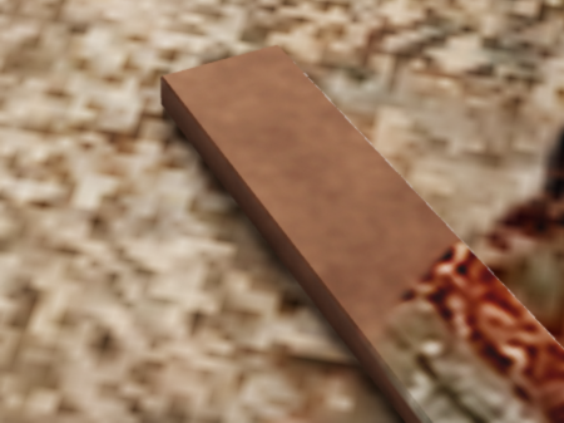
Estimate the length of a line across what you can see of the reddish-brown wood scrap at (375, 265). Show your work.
Real size: about 3.4 cm
Endpoints: (323, 315), (434, 211)
Apparent size = sqrt((434 - 323)^2 + (315 - 211)^2) = 152 px
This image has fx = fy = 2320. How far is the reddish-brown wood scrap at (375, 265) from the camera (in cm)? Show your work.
Depth = focal length * real size / apparent size = 2320 * 3.4 / 152 = 51.9 cm
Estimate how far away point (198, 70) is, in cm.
53.5
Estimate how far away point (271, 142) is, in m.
0.520
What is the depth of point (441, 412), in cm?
46.8
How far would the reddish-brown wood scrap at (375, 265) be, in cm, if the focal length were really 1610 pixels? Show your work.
Depth = focal length * real size / apparent size = 1610 * 3.4 / 152 = 36.0 cm
